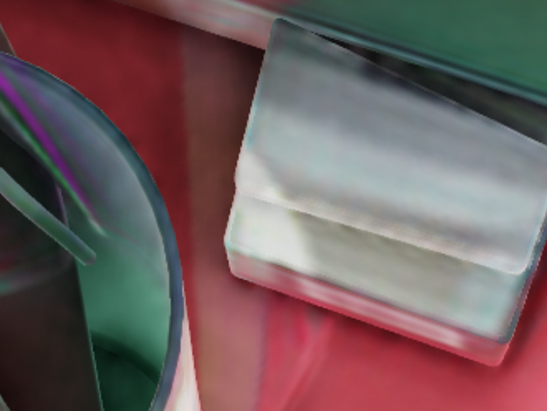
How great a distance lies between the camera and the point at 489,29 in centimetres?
21.5

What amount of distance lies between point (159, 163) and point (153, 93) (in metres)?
0.01

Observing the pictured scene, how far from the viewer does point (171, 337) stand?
0.14 metres

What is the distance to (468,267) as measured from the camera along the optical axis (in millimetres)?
225

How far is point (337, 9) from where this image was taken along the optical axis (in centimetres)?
22.9

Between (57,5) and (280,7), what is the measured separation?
0.05 m

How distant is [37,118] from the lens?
6.63 inches

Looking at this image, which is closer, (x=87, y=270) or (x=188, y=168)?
(x=87, y=270)

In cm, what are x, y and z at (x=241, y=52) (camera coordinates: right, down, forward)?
(-0.6, -2.8, 26.0)

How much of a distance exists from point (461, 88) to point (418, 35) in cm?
1.5

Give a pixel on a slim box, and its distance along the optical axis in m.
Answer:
[358, 131], 0.229 m

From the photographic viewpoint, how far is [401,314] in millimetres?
226

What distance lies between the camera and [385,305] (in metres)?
0.23

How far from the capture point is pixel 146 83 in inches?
10.16

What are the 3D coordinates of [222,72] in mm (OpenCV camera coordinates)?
(-9, -25, 258)

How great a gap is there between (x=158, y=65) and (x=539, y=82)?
2.85 inches

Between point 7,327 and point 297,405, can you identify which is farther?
point 297,405
